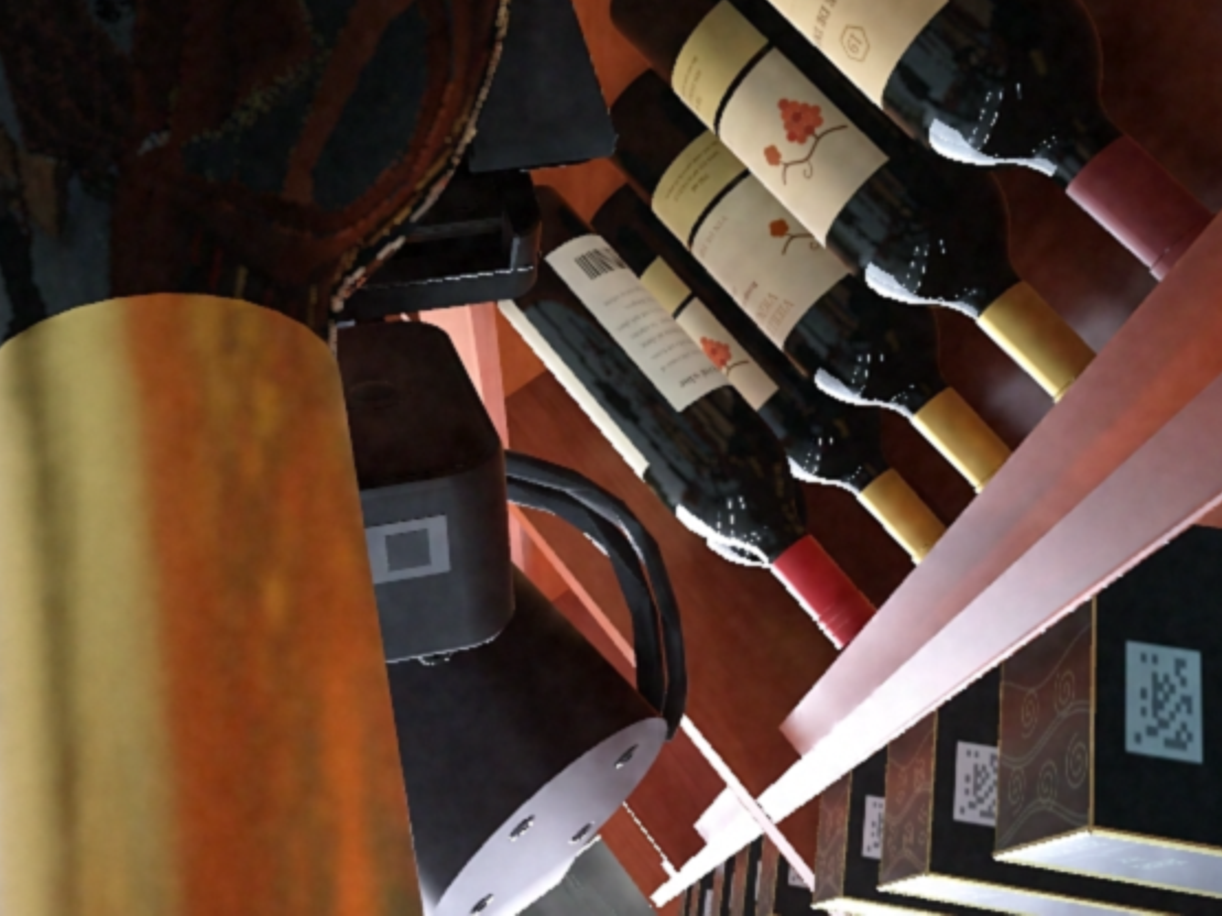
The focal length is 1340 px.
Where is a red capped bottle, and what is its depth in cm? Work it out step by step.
Location: (661, 408)
Endpoints: (632, 468), (730, 381)
Apparent span = sqrt((730 - 632)**2 + (468 - 381)**2) = 131 px
Real span ~ 7.0 cm
Depth = focal length * real span / apparent span = 1340 * 7.0 / 131 = 71.6 cm
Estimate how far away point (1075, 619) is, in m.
0.420
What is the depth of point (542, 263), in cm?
73.1
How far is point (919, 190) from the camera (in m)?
0.573
